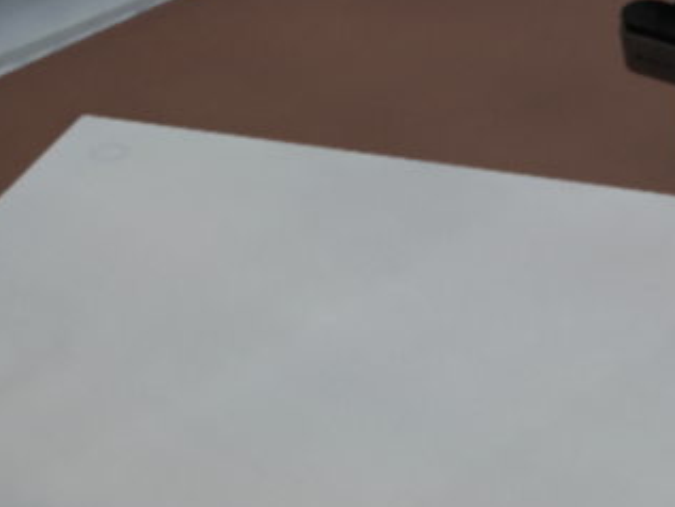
> Find the distance between the point at (586,416) and the camera.
Options: 179 cm | 122 cm | 57 cm | 83 cm
83 cm
> Compute the depth of the point at (380,56) in camera coordinates.
Options: 364 cm | 173 cm
173 cm
> distance from the point at (7,284) to the point at (586,416)?
Options: 207 cm | 47 cm | 99 cm | 23 cm
23 cm
> The point at (184,3) closer than 82 cm to the lens?
Options: Yes | No
No
> How much distance separates the camera from the point at (571,82)?
Options: 168 cm | 45 cm | 23 cm | 87 cm
168 cm
> Tell me how far into the scene the point at (539,316) sits, measured from the camera.
Options: 58 cm | 89 cm
89 cm
